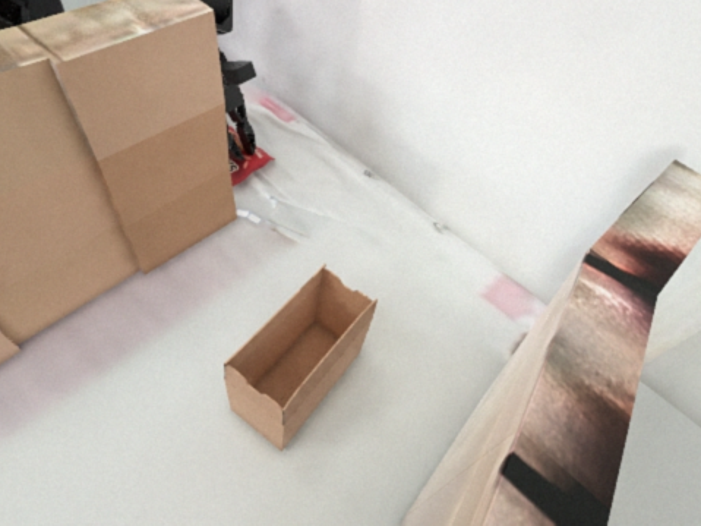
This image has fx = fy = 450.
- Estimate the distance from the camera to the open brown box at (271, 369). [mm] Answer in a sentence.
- Its depth is about 775 mm.
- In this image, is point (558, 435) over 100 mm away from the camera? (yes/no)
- Yes
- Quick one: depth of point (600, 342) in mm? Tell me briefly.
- 400 mm.
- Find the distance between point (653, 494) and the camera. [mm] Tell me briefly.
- 743 mm, roughly.
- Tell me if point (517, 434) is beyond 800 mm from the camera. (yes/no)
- No
